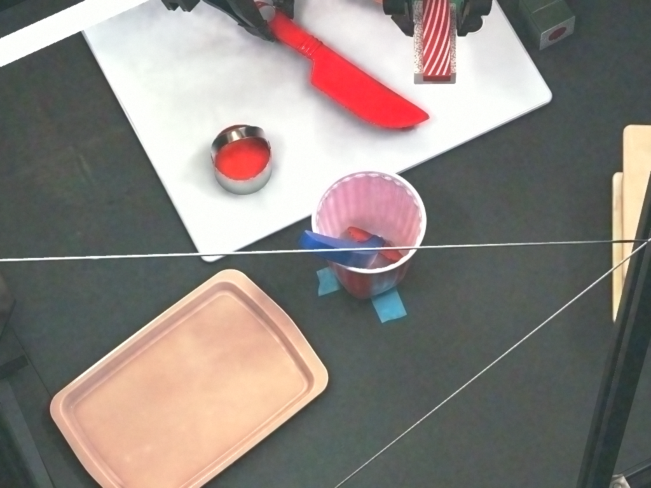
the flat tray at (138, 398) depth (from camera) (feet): 7.5
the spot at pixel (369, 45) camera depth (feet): 7.9
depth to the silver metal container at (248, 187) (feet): 7.7
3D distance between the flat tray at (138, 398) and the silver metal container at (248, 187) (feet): 0.7
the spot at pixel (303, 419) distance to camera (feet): 7.5
